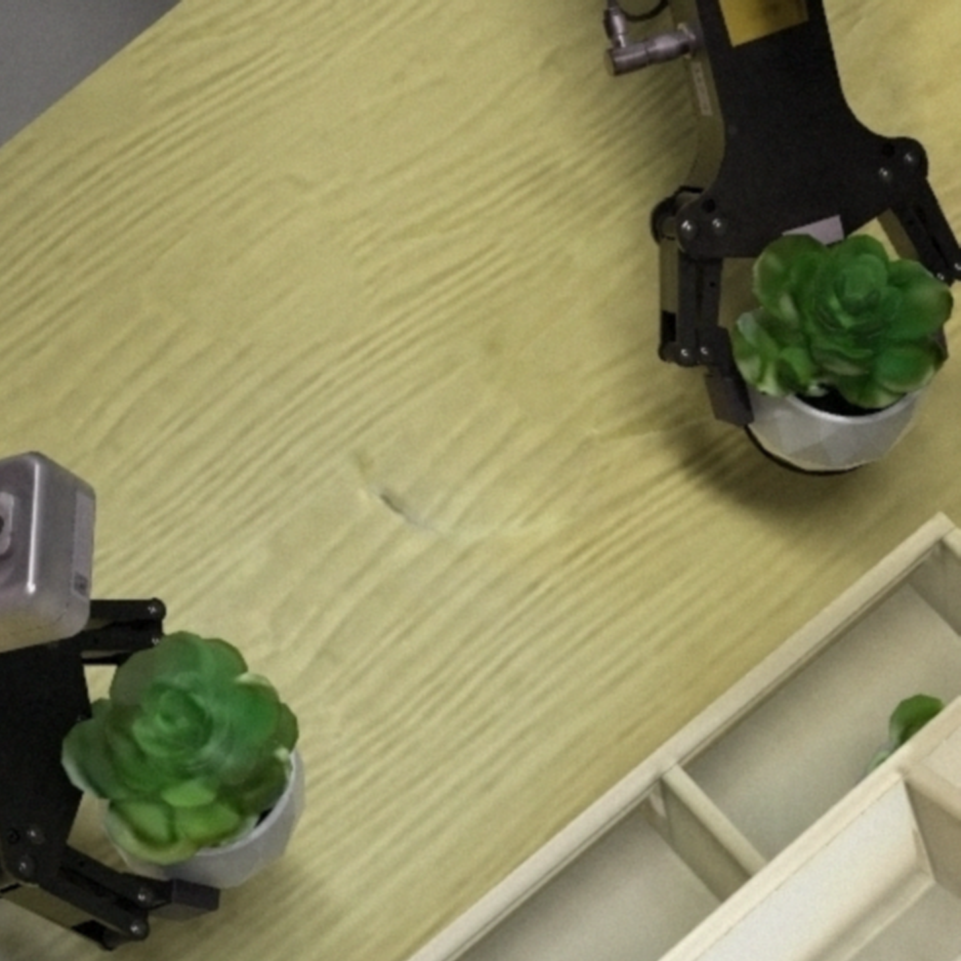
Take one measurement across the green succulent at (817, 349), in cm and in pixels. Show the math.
Physical size ~ 6.7 cm
Edges: (736, 322), (929, 386)
Apparent size = sqrt((929 - 736)**2 + (386 - 322)**2) = 203 px
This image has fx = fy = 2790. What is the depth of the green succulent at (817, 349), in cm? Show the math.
Depth = focal length * physical size / apparent size = 2790 * 6.7 / 203 = 92.1 cm
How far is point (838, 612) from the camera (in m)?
0.922
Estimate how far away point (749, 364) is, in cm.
91.4
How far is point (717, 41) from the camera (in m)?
0.901
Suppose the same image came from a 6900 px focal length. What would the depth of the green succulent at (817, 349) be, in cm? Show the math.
Depth = focal length * physical size / apparent size = 6900 * 6.7 / 203 = 227.7 cm
